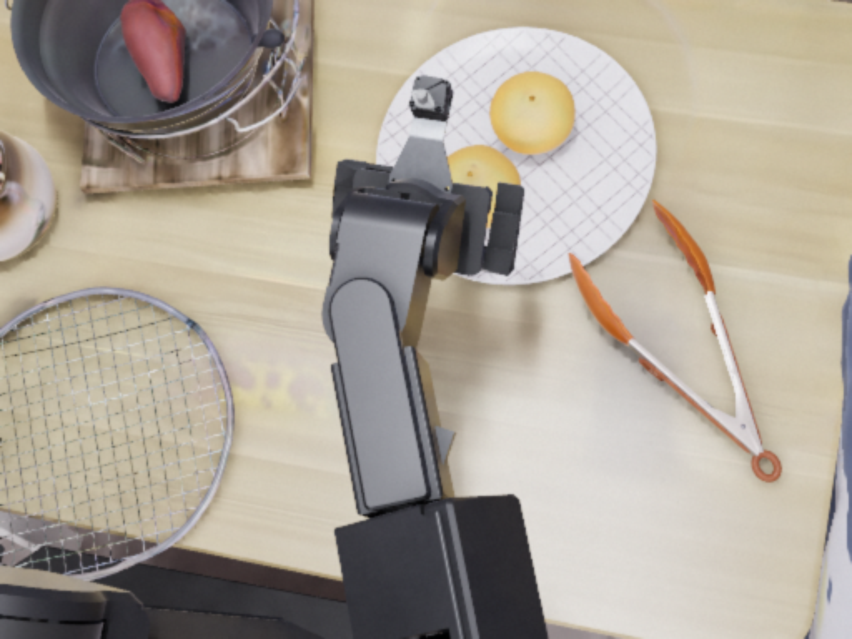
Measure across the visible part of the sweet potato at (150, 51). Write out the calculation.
Actual size ≈ 5.0 cm
Edge pixels: (128, 51), (184, 51)
Size in the image = 184 - 128 = 56 px
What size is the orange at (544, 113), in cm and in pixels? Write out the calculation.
Actual size ≈ 7.6 cm
Edge pixels: (489, 113), (575, 113)
Size in the image = 575 - 489 = 86 px
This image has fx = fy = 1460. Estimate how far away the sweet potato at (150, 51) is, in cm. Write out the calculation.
Distance from the camera = focal length * actual size / size in the image = 1460 * 5.0 / 56 = 130.4 cm
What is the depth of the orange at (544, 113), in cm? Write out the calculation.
Distance from the camera = focal length * actual size / size in the image = 1460 * 7.6 / 86 = 129.0 cm
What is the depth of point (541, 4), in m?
1.377
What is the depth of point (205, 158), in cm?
133.9
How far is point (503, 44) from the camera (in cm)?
136.0
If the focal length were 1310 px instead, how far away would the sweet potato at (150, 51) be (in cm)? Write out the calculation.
Distance from the camera = focal length * actual size / size in the image = 1310 * 5.0 / 56 = 117.0 cm
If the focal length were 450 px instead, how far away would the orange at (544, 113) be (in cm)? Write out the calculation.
Distance from the camera = focal length * actual size / size in the image = 450 * 7.6 / 86 = 39.8 cm
